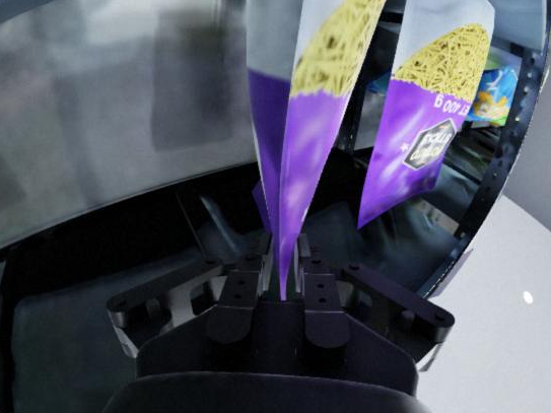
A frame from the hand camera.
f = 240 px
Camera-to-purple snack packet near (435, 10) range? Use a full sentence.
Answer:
As far as I can tell, the purple snack packet near (435, 10) is 13.0 cm from the camera.
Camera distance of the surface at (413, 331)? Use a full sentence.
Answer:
Looking through the camera, the surface at (413, 331) is about 7.1 cm away.
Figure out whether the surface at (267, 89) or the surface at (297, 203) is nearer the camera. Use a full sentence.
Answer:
Of the surface at (297, 203) and the surface at (267, 89), the camera is closer to the surface at (267, 89).
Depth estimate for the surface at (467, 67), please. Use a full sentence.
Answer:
Looking through the camera, the surface at (467, 67) is about 15.1 cm away.
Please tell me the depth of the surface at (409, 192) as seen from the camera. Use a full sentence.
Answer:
The surface at (409, 192) lies at roughly 31.4 cm from the camera.
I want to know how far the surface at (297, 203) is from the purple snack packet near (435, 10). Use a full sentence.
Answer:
Between the surface at (297, 203) and the purple snack packet near (435, 10), the distance is 21.5 cm.
